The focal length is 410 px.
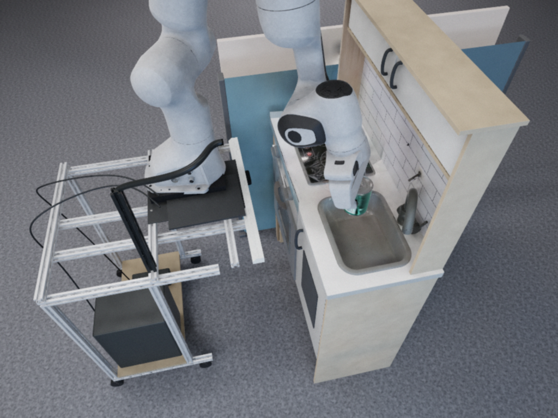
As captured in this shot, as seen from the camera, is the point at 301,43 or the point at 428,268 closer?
the point at 301,43

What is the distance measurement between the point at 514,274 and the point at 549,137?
97.9 cm

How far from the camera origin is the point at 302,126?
0.840 metres

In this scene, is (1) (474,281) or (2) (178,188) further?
(1) (474,281)

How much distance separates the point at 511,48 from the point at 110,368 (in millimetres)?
1669

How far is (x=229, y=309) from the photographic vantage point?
1.588 meters

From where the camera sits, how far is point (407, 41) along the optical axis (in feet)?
2.525

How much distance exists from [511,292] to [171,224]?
1.350 meters

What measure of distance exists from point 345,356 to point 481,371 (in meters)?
0.534

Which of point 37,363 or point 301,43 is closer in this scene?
point 301,43

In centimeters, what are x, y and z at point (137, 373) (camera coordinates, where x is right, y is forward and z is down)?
(-46.6, 135.5, 54.4)

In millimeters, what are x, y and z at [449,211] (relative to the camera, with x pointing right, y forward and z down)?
(323, 776, 6)

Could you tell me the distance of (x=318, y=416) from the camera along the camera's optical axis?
1.339 m

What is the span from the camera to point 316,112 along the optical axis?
2.702ft

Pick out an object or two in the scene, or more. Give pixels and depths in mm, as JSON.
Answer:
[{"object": "oven door", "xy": [286, 226], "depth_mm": 1412}]

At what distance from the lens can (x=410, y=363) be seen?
1.445m

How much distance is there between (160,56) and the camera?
823 millimetres

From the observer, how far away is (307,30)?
0.712 meters
